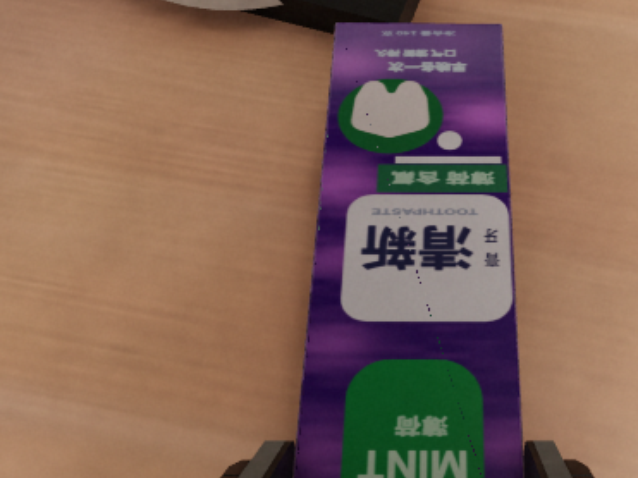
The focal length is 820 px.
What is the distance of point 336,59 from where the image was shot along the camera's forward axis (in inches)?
10.50

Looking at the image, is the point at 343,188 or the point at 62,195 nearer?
the point at 343,188

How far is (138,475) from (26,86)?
0.526 feet

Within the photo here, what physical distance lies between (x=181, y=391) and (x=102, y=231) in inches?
2.68

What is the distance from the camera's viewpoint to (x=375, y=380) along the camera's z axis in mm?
203

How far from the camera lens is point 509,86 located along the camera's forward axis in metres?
0.31

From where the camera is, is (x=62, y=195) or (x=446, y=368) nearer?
(x=446, y=368)

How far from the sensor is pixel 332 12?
0.31m

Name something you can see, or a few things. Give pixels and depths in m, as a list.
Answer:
- purple box (415,227): 0.227 m

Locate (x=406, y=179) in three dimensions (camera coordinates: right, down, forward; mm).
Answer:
(26, -17, 237)

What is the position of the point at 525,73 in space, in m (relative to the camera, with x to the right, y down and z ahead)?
(0.079, -0.063, 0.308)

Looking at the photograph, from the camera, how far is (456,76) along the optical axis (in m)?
0.26

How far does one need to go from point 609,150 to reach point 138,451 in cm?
19.2

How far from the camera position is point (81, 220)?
0.31m

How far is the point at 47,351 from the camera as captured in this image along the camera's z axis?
28.6 cm

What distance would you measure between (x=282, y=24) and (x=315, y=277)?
14.6 cm

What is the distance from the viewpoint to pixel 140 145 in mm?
318
